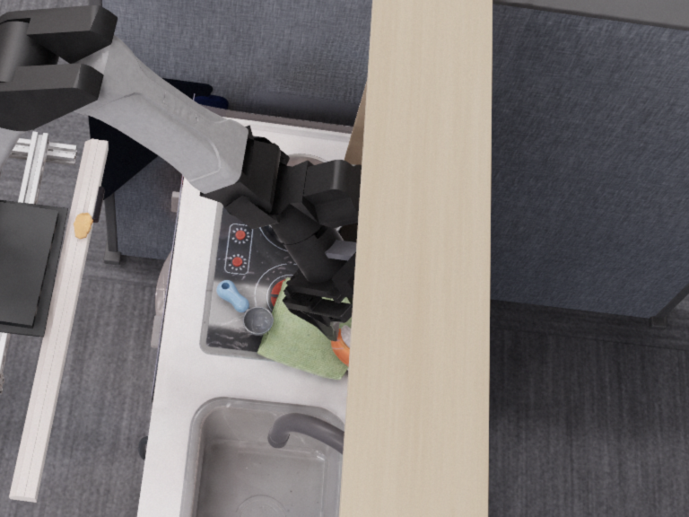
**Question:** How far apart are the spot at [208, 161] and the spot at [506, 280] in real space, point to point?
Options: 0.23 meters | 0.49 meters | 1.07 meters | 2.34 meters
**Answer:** 1.07 meters

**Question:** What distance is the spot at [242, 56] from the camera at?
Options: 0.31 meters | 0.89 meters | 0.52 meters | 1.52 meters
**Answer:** 1.52 meters

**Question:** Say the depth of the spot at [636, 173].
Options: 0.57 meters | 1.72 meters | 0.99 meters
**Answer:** 1.72 meters

